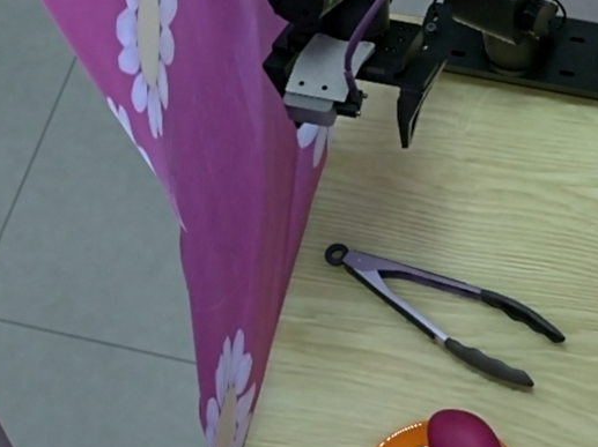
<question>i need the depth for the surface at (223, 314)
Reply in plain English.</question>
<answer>I'd estimate 2.46m.</answer>
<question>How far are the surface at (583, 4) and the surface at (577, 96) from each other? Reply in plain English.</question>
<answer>It's about 0.99m.</answer>
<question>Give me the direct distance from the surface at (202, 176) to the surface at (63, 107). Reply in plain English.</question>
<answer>Approximately 1.42m.</answer>
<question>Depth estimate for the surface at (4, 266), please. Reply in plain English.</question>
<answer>3.63m from the camera.</answer>
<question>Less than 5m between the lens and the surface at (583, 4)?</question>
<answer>Yes</answer>
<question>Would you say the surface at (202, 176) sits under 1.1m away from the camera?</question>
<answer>No</answer>
